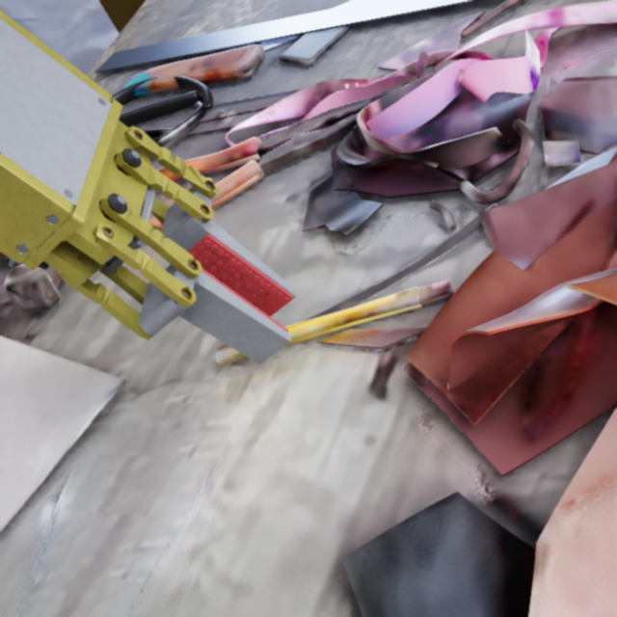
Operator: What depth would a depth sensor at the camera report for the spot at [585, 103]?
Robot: 0.638 m.
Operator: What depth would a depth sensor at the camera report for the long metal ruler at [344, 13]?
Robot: 0.839 m.
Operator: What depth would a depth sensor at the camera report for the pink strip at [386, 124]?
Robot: 0.686 m.
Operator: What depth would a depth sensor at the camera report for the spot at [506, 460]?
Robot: 0.483 m.
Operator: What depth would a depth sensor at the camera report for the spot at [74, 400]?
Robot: 0.638 m.
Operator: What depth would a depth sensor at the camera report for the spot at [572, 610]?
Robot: 0.398 m.
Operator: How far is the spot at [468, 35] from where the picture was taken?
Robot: 0.748 m.
